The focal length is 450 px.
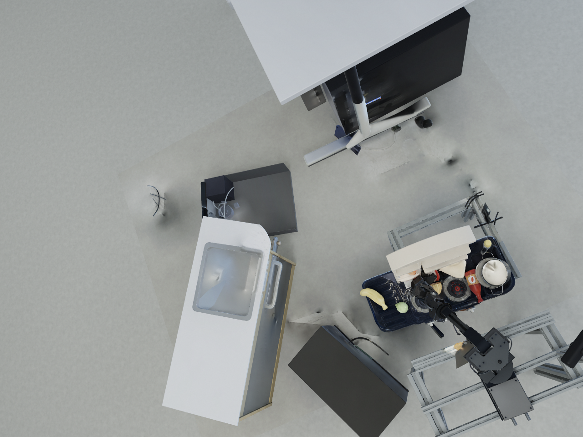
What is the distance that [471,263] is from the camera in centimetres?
147.3

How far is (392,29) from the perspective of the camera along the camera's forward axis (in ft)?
4.858

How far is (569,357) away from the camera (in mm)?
1022

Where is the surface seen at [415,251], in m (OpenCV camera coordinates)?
(0.324, 0.087, 1.183)

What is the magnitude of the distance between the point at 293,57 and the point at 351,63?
0.678 ft

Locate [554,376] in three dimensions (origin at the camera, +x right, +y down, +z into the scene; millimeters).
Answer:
(906, 545, 1563)

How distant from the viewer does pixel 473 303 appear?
1.445m

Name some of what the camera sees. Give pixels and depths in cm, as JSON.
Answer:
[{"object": "silver metal pot", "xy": [498, 277], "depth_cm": 145.0}, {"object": "red ketchup bottle", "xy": [471, 280], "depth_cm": 143.0}]

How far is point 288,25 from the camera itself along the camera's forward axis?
1.590 metres

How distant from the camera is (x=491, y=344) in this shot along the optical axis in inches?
42.23

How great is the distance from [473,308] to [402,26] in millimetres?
939

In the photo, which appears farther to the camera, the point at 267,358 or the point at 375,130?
the point at 375,130

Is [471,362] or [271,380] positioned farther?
[271,380]

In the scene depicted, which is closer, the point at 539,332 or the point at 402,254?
the point at 402,254

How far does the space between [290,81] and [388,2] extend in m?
0.414

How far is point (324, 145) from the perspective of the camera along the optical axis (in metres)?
2.203

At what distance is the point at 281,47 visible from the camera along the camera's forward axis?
5.172 feet

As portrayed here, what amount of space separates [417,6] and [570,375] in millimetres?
1233
